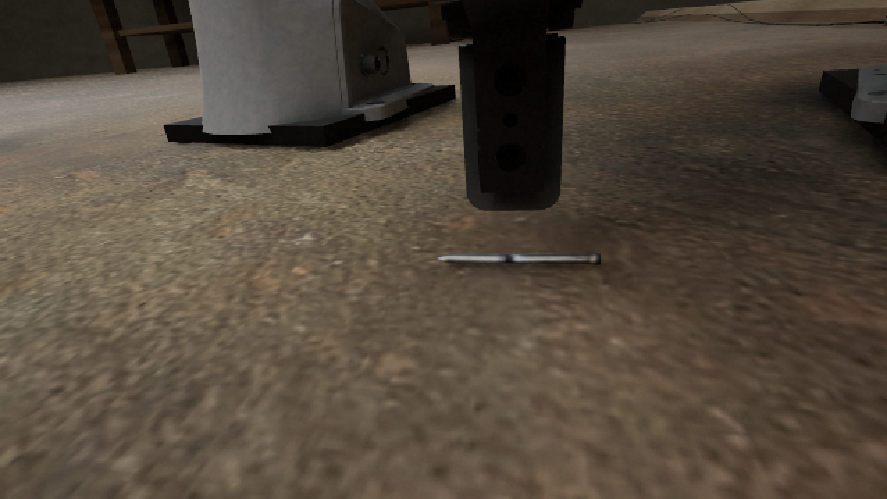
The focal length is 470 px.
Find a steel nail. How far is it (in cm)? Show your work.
Position in the image: (573, 259)
Edge pixels: (436, 259), (600, 259)
Span in pixels = 600 - 436 = 164 px
Real span ≈ 4.8 cm
Depth = focal length * real span / span in pixels = 470 * 4.8 / 164 = 13.8 cm
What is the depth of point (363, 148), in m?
0.316
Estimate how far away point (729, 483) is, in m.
0.072
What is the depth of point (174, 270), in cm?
16.0
